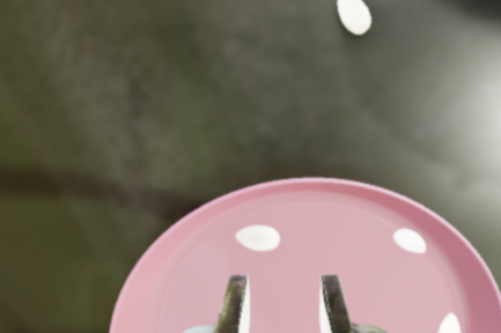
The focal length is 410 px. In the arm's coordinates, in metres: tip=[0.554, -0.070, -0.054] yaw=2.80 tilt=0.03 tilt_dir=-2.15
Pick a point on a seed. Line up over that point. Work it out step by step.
Seed: at (409, 238)
Where the gripper would land: (282, 248)
Offset right in the image ≈ 0.060 m
Offset up in the image ≈ 0.007 m
Image right, in the arm's axes = (cos(yaw), sin(yaw)) = (cos(2.80), sin(2.80)) = (-0.942, 0.335)
Image up, in the arm's axes = (-sin(yaw), cos(yaw)) = (-0.335, -0.942)
Move = offset right × image right + offset up × image up = 0.060 × (-0.942, 0.335) + 0.007 × (-0.335, -0.942) = (-0.059, 0.014) m
Goal = tip + move = (0.554, -0.070) + (-0.059, 0.014) = (0.495, -0.056) m
Distance to move = √((-0.059)² + 0.014²) = 0.061 m
Lined up to begin with (within 0.02 m)? 0.061 ≥ 0.02, so no
